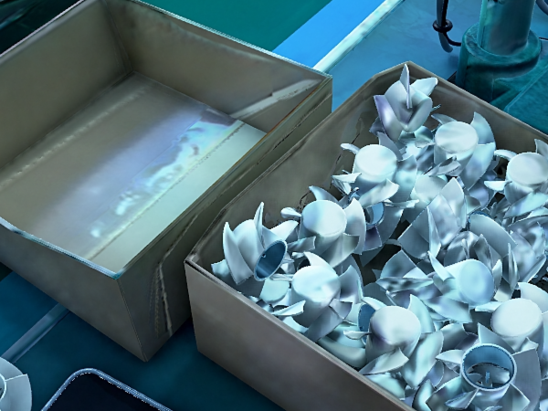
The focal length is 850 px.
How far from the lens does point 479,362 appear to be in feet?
1.268

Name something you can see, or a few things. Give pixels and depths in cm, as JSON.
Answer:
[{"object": "boxed fan rotor", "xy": [471, 162], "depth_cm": 47.2}]

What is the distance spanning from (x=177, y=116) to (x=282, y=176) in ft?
0.537

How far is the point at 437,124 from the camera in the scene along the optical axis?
1.695ft

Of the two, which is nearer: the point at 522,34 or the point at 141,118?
the point at 522,34

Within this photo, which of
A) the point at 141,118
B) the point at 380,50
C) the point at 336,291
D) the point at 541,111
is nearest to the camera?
the point at 336,291

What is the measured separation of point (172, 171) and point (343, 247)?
0.557 feet

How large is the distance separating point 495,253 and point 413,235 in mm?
43

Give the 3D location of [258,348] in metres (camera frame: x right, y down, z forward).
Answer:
(-0.007, 0.070, 0.420)

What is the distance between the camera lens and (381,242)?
1.518 feet

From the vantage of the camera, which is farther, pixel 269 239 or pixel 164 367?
pixel 164 367

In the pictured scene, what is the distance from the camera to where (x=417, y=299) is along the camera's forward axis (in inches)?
15.94

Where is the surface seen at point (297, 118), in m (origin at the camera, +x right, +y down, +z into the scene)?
(0.013, -0.050, 0.493)

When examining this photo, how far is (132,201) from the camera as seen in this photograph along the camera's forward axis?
1.785ft

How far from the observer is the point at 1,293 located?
50.6 centimetres

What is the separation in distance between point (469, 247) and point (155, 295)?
0.163m

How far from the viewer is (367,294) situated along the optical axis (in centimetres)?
46.2

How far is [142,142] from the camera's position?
582 mm
